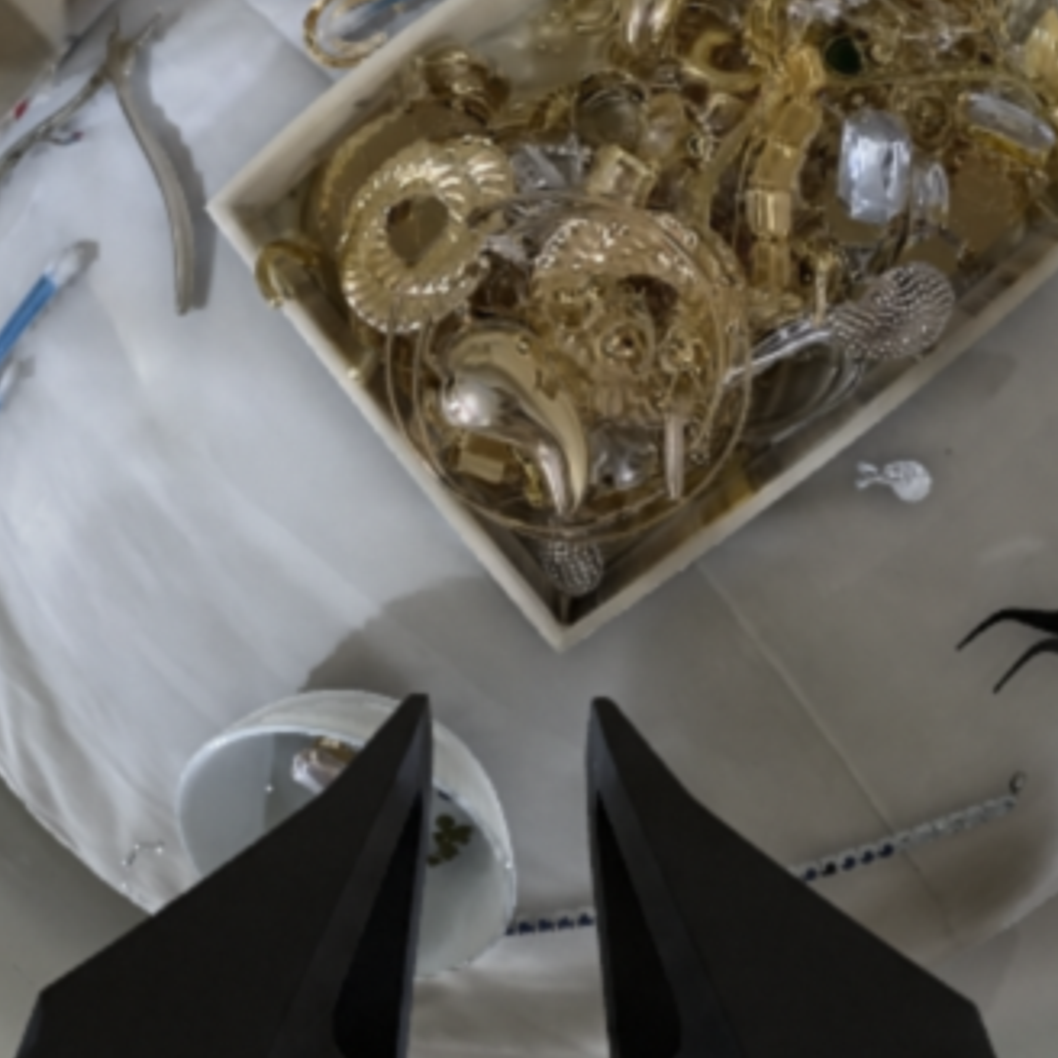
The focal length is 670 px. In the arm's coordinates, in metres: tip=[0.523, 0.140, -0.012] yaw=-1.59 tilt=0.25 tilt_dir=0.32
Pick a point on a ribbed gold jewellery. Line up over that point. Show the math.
Ribbed gold jewellery: pixel (366, 272)
Going straight down, the gripper lands at: (531, 600)
Offset right in the image ~ -0.035 m
Offset up in the image ~ 0.074 m
Image right, in the arm's axes = (cos(yaw), sin(yaw)) = (cos(-1.59), sin(-1.59)) = (-0.019, -1.000)
Image up, in the arm's axes = (-sin(yaw), cos(yaw)) = (1.000, -0.019)
Move = offset right * image right + offset up * image up = -0.035 * (-0.019, -1.000) + 0.074 * (1.000, -0.019) = (0.075, 0.034) m
New position = tip + move = (0.523, 0.140) + (0.075, 0.034) = (0.598, 0.174) m
Length of the move = sqrt(0.075**2 + 0.034**2) = 0.082 m
Lined up before moving (within 0.02 m)? 0.082 >= 0.02, so no
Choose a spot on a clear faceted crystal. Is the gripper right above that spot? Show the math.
Clear faceted crystal: pixel (866, 169)
Going straight down, the gripper lands at: (531, 600)
Offset right in the image ~ 0.066 m
Offset up in the image ~ 0.101 m
Image right, in the arm's axes = (cos(yaw), sin(yaw)) = (cos(-1.59), sin(-1.59)) = (-0.019, -1.000)
Image up, in the arm's axes = (-sin(yaw), cos(yaw)) = (1.000, -0.019)
Move = offset right * image right + offset up * image up = 0.066 * (-0.019, -1.000) + 0.101 * (1.000, -0.019) = (0.100, -0.068) m
New position = tip + move = (0.523, 0.140) + (0.100, -0.068) = (0.623, 0.072) m
Length of the move = sqrt(0.100**2 + (-0.068)**2) = 0.121 m
Lined up (within 0.02 m)? 0.121 >= 0.02, so no
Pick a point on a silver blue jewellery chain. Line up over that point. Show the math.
Silver blue jewellery chain: pixel (840, 862)
Going straight down, the gripper lands at: (531, 600)
Offset right in the image ~ 0.095 m
Offset up in the image ~ -0.082 m
Image right, in the arm's axes = (cos(yaw), sin(yaw)) = (cos(-1.59), sin(-1.59)) = (-0.019, -1.000)
Image up, in the arm's axes = (-sin(yaw), cos(yaw)) = (1.000, -0.019)
Move = offset right * image right + offset up * image up = 0.095 * (-0.019, -1.000) + (-0.082) * (1.000, -0.019) = (-0.084, -0.093) m
New position = tip + move = (0.523, 0.140) + (-0.084, -0.093) = (0.439, 0.047) m
Length of the move = sqrt((-0.084)**2 + (-0.093)**2) = 0.125 m
Lined up before moving (within 0.02 m)? 0.125 >= 0.02, so no
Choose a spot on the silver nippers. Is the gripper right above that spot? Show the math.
Silver nippers: pixel (127, 46)
Going straight down, the gripper lands at: (531, 600)
Offset right in the image ~ -0.112 m
Offset up in the image ~ 0.144 m
Image right, in the arm's axes = (cos(yaw), sin(yaw)) = (cos(-1.59), sin(-1.59)) = (-0.019, -1.000)
Image up, in the arm's axes = (-sin(yaw), cos(yaw)) = (1.000, -0.019)
Move = offset right * image right + offset up * image up = -0.112 * (-0.019, -1.000) + 0.144 * (1.000, -0.019) = (0.146, 0.109) m
New position = tip + move = (0.523, 0.140) + (0.146, 0.109) = (0.669, 0.249) m
Length of the move = sqrt(0.146**2 + 0.109**2) = 0.182 m
Lined up (within 0.02 m)? 0.182 >= 0.02, so no
